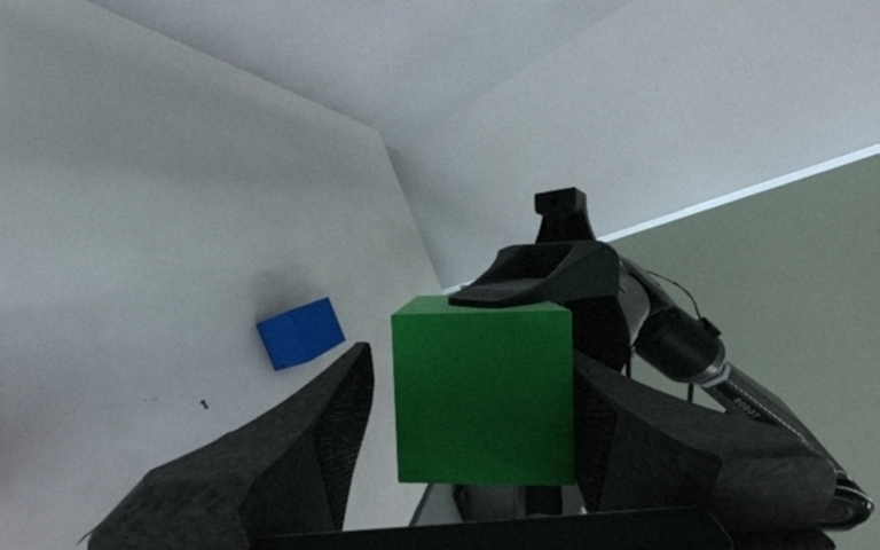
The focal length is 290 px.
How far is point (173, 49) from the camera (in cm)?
28.8
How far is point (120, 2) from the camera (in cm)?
24.9
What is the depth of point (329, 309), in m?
0.289
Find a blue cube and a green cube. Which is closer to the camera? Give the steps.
Blue cube: pixel (289, 340), depth ~ 25.6 cm
Green cube: pixel (452, 366), depth ~ 8.0 cm
Comparison: 8.0 < 25.6
Answer: green cube
